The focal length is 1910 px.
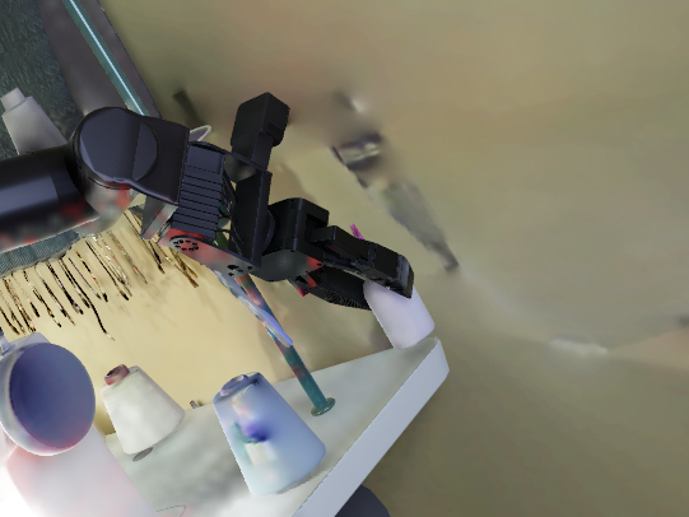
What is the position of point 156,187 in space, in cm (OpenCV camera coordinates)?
(-16.1, -6.0, 163.5)

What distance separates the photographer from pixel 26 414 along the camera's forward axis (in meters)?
1.681

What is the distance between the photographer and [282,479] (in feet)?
5.677

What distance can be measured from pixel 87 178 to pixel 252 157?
195 millimetres

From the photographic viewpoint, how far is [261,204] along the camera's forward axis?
1.756 metres

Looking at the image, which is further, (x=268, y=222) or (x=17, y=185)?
(x=268, y=222)

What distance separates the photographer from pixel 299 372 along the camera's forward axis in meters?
1.870

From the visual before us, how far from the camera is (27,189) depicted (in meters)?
1.625

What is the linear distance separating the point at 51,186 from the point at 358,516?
20.11 inches

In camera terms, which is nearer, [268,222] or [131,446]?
[268,222]

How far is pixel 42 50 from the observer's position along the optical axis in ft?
6.457

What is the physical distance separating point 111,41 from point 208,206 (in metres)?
0.305

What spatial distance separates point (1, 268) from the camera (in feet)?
7.043

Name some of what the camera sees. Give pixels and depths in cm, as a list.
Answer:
- squeeze bottle (397,313): 185.7 cm
- pale thread cone (31,136): 193.4 cm
- white thread cone (133,404): 208.3 cm
- sewing machine hand wheel (45,420): 169.3 cm
- thread stand (254,303): 185.2 cm

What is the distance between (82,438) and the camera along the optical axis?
5.657ft

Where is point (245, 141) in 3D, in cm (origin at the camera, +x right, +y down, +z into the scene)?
(-9.3, -10.9, 178.4)

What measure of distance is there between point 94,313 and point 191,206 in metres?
0.456

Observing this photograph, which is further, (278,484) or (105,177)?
(278,484)
